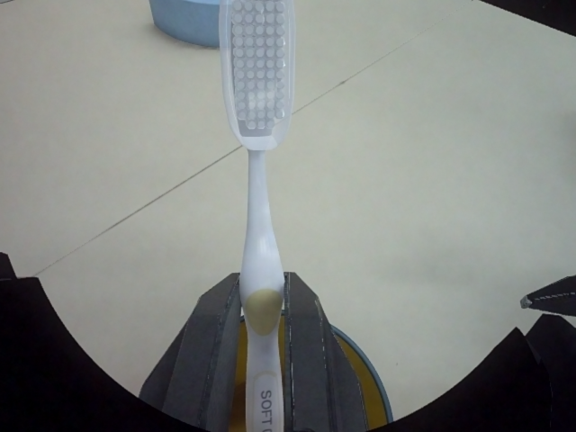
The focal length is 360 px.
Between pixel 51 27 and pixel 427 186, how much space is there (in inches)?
18.94

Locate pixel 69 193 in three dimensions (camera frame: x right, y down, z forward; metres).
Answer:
(-0.177, -0.018, 0.295)

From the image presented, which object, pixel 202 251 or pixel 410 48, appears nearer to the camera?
pixel 202 251

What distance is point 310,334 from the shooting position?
79 millimetres

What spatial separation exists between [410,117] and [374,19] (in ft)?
0.724

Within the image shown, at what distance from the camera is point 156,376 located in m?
0.078

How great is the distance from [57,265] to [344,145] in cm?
26.0

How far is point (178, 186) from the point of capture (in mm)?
308

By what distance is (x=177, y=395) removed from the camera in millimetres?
68

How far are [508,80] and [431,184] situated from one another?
228 millimetres

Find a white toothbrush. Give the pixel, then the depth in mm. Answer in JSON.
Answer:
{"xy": [270, 98], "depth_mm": 78}

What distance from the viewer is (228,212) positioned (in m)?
0.295

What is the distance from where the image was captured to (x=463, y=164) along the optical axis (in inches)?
13.71

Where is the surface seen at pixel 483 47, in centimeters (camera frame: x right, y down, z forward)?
(26.5, -22.8, 49.1)

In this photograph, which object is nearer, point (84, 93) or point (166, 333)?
point (166, 333)

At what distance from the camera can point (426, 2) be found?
567 millimetres

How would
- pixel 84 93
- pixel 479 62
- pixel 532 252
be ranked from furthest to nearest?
pixel 479 62, pixel 84 93, pixel 532 252

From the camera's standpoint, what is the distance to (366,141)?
1.177 feet
